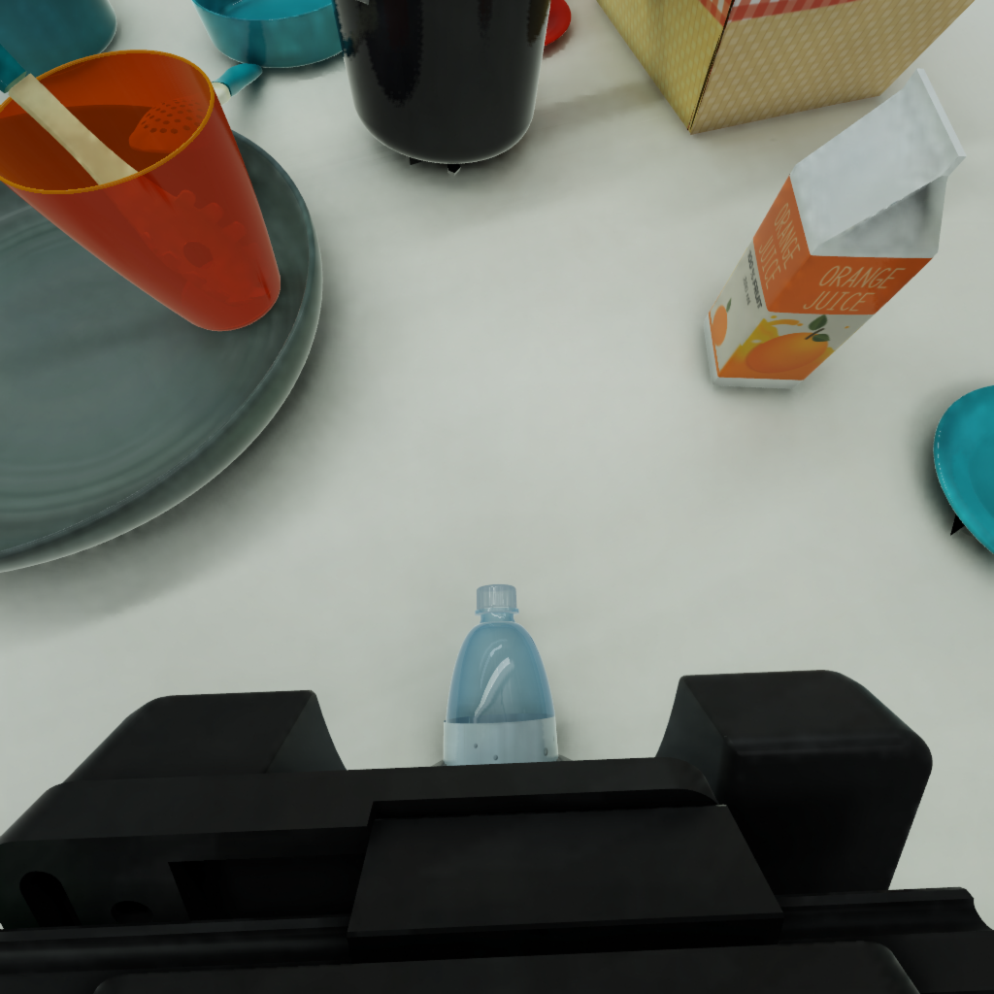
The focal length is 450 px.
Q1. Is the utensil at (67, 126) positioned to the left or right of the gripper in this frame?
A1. left

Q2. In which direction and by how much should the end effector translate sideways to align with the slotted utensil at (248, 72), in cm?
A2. left 15.6 centimeters

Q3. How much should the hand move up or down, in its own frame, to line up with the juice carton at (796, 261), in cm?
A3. up 15.8 centimeters

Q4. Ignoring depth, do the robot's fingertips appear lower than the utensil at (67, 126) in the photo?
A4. yes

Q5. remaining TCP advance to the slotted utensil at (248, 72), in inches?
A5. 9.9 inches

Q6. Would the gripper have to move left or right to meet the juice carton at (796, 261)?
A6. right

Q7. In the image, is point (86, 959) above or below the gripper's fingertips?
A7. below

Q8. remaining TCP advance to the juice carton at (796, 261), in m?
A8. 0.061 meters

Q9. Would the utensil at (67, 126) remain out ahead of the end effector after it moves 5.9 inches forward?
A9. no

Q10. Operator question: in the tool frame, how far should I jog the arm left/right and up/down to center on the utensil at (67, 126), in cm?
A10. left 16.1 centimeters; up 20.9 centimeters

